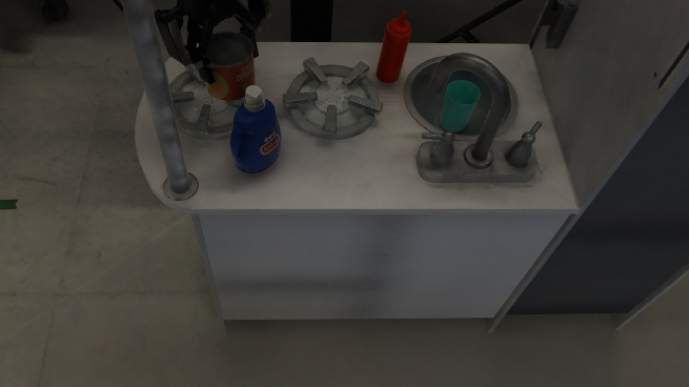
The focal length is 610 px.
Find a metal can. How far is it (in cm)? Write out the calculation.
Pixel: (238, 76)
Endpoints: (208, 90), (254, 73)
Apparent size = sqrt((254 - 208)^2 + (90 - 73)^2) = 49 px
Real size ≈ 6.2 cm
Depth = focal length * real size / apparent size = 610 * 6.2 / 49 = 77.2 cm
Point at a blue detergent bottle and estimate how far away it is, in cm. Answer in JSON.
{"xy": [251, 130], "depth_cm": 72.5}
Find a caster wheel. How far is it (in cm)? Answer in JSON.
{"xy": [47, 0], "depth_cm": 152.4}
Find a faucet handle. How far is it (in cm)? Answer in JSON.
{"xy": [525, 146], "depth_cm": 77.0}
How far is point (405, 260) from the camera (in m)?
0.910
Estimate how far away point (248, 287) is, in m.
0.981
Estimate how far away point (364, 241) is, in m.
0.858
